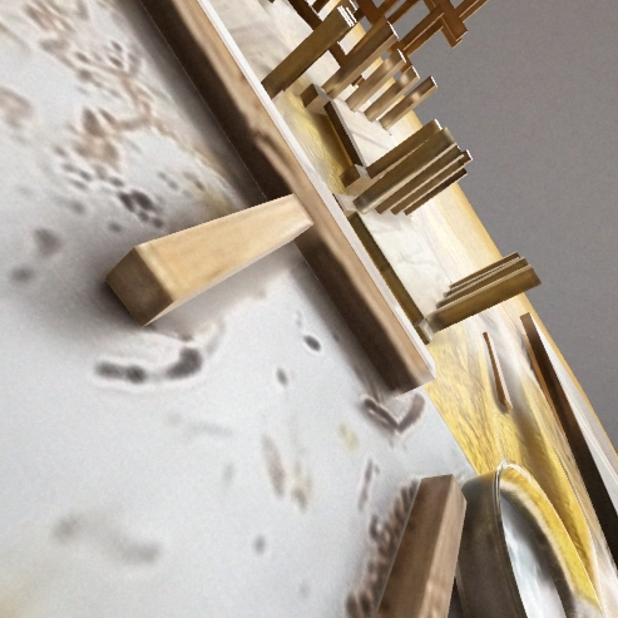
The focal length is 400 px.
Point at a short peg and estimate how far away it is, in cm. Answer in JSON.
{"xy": [218, 243], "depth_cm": 8.6}
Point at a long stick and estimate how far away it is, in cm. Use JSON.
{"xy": [396, 361], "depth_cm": 13.6}
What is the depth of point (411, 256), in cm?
27.1
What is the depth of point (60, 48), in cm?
9.4
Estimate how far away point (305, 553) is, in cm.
8.1
